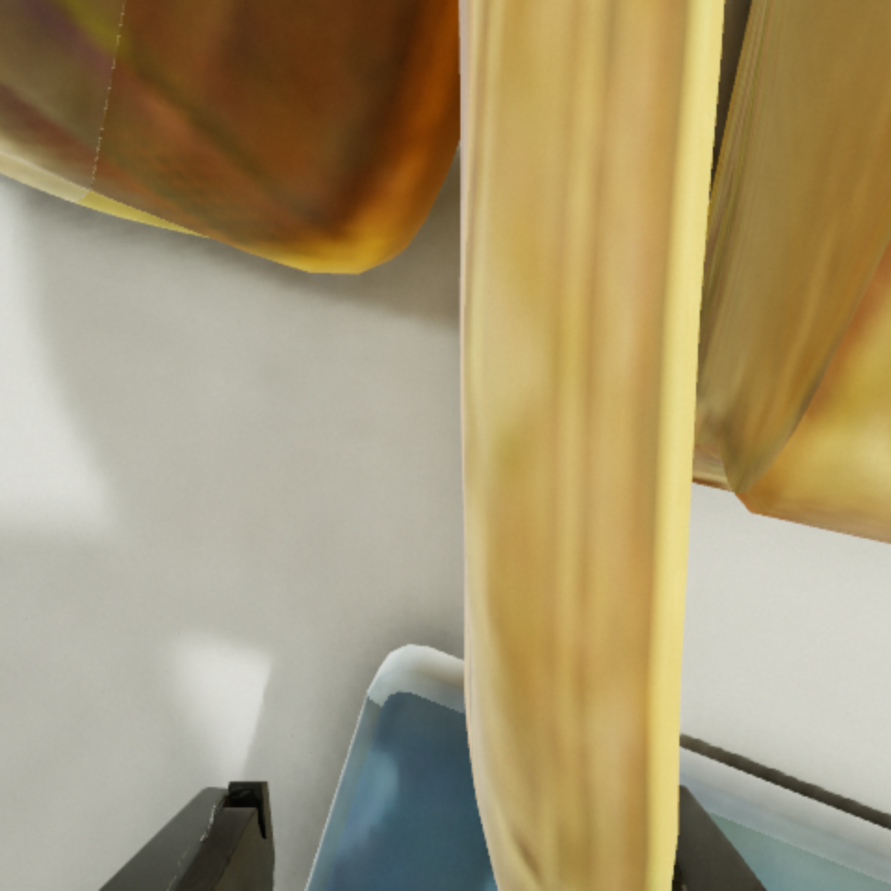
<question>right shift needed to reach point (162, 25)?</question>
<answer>no</answer>
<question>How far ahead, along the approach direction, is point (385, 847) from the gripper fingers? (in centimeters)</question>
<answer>1.5 centimeters</answer>
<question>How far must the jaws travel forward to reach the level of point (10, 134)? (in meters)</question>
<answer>0.023 meters</answer>
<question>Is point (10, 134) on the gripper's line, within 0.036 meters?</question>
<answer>no</answer>
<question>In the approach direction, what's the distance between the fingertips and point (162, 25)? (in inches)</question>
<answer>0.6 inches</answer>
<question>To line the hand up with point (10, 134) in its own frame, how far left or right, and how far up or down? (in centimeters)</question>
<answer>left by 3.4 centimeters, up by 5.2 centimeters</answer>
